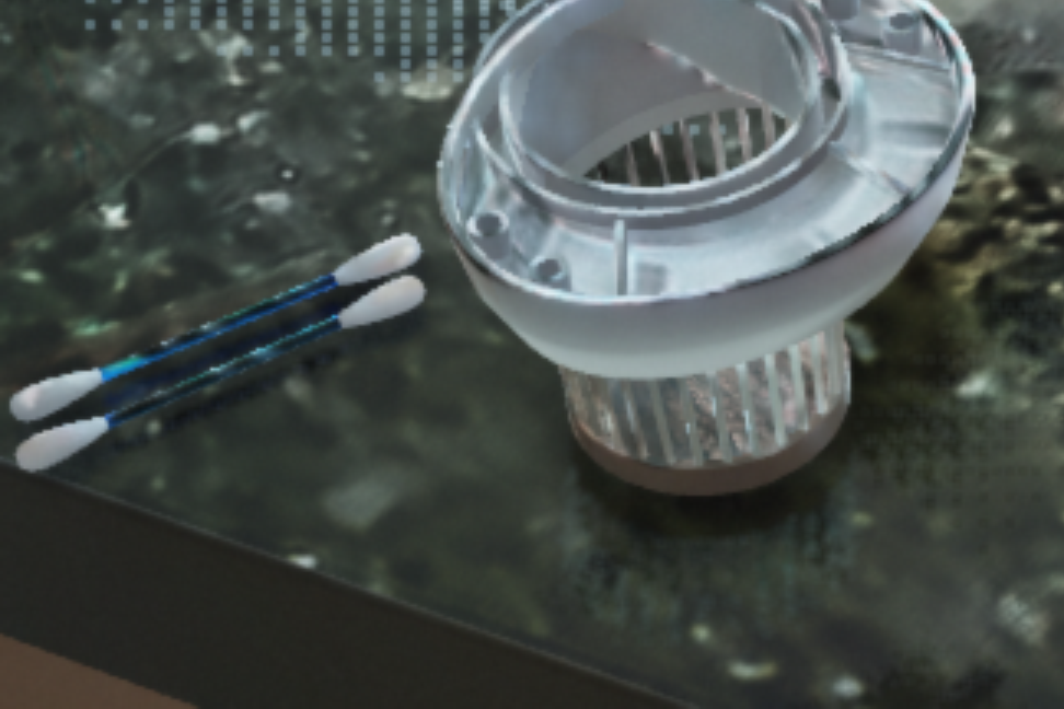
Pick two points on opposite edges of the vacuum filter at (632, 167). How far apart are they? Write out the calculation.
Actual span ≈ 7.8 cm
Endpoints: (470, 89), (881, 288)
Span in pixels = √((881 − 470)² + (288 − 89)²) = 457 px
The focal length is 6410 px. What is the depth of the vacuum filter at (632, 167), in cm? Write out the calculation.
Distance from the camera = focal length × actual span / span in pixels = 6410 × 7.8 / 457 = 109.4 cm
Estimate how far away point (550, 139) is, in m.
1.08
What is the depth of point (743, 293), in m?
1.02
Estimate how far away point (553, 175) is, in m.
1.05
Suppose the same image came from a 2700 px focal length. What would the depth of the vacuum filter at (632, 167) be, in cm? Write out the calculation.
Distance from the camera = focal length × actual span / span in pixels = 2700 × 7.8 / 457 = 46.1 cm
